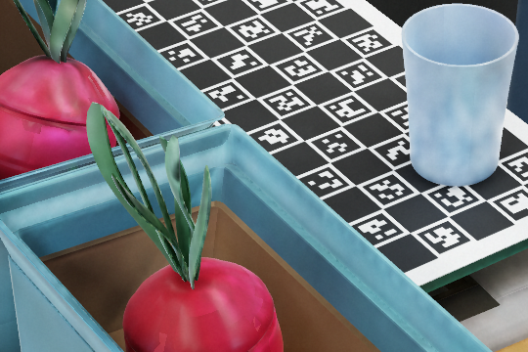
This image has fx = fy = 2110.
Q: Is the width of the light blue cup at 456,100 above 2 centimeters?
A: yes
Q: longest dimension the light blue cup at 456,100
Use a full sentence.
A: The span of the light blue cup at 456,100 along its longest direction is 7.8 centimeters.
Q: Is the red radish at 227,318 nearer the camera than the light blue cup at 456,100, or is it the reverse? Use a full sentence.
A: In this photo, of the red radish at 227,318 and the light blue cup at 456,100, the one closer to the camera is the red radish.
